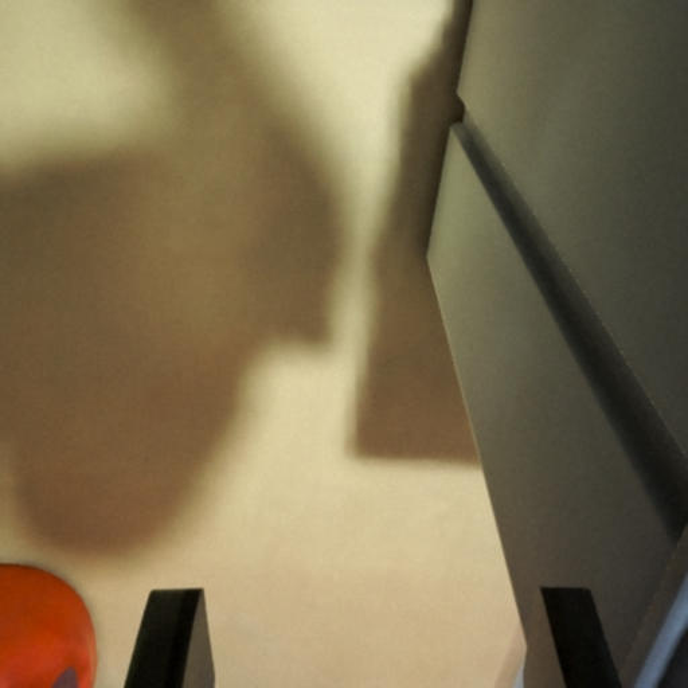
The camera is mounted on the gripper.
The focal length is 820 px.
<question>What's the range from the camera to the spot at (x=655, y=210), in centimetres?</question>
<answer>roughly 19.8 cm</answer>
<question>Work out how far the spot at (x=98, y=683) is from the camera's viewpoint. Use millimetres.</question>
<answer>roughly 682 mm</answer>
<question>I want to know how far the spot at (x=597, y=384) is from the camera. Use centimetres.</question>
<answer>roughly 22.8 cm</answer>
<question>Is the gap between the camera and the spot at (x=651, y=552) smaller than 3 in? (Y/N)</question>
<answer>N</answer>
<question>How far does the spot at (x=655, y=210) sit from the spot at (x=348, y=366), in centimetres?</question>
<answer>roughly 35.2 cm</answer>
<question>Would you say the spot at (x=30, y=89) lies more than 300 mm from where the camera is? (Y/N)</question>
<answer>Y</answer>
